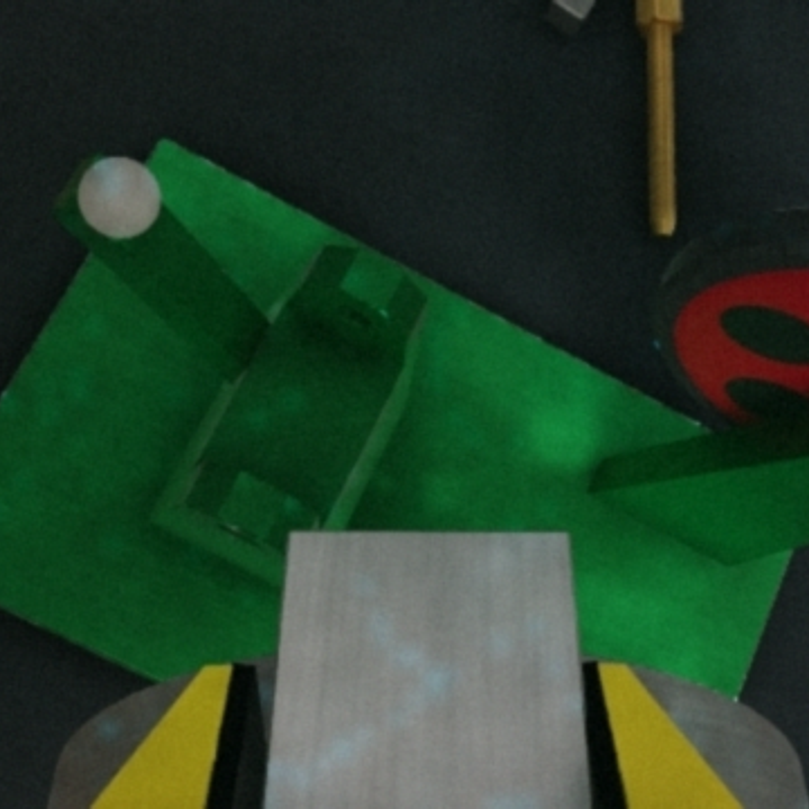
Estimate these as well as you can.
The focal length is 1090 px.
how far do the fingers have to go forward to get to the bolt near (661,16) ~29.1cm.
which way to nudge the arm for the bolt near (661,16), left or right Right.
